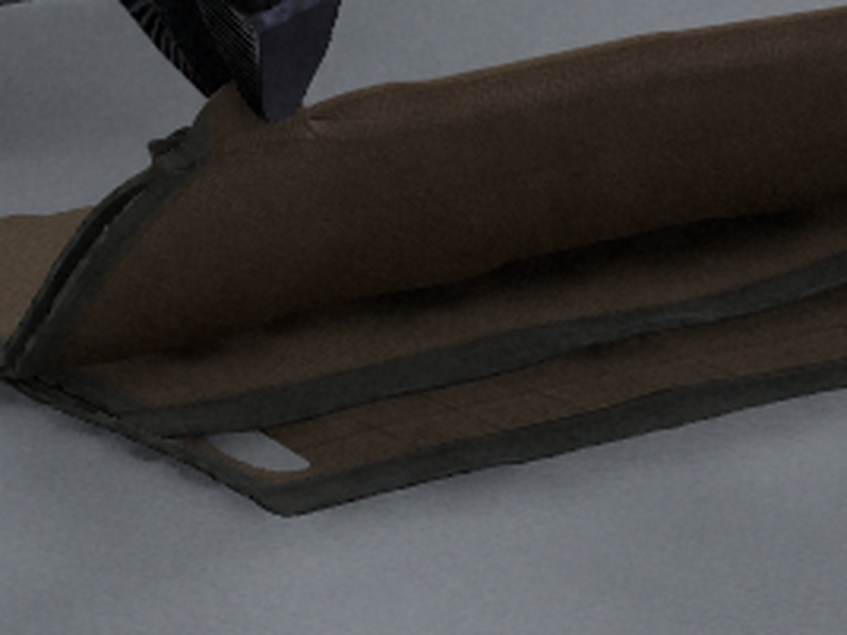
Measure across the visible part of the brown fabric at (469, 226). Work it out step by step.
Real span ≈ 10.3 cm
Endpoints: (435, 79), (524, 463)
Span in the image = √((524 − 435)² + (463 − 79)²) = 394 px
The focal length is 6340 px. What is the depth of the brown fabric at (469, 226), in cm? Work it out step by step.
Distance = focal length × real span / span in the image = 6340 × 10.3 / 394 = 165.7 cm
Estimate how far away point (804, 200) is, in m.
1.841
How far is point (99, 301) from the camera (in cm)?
164.7
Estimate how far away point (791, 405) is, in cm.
171.0
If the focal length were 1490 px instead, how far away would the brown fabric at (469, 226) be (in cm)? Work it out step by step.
Distance = focal length × real span / span in the image = 1490 × 10.3 / 394 = 39.0 cm
